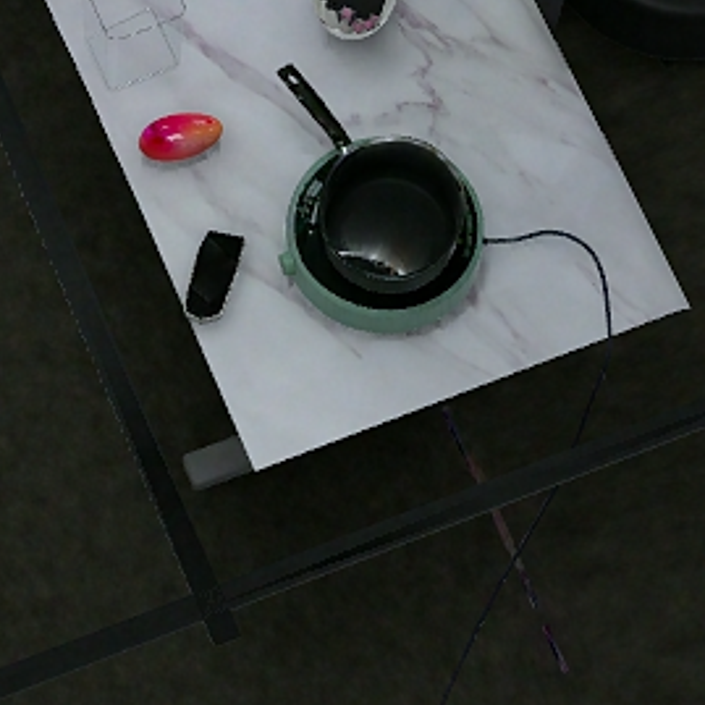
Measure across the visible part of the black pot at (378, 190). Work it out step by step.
Actual size ≈ 16.9 cm
Edges: (322, 184), (440, 152)
Size in the image = sqrt((440 - 322)^2 + (184 - 152)^2) = 122 px
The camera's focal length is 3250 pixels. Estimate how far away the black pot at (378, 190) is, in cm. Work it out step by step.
Depth = focal length * actual size / size in the image = 3250 * 16.9 / 122 = 450.2 cm
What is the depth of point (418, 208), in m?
4.500
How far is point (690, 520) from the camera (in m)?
5.156
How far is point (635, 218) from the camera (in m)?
4.576
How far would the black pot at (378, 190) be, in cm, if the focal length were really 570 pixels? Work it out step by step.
Depth = focal length * actual size / size in the image = 570 * 16.9 / 122 = 79.0 cm
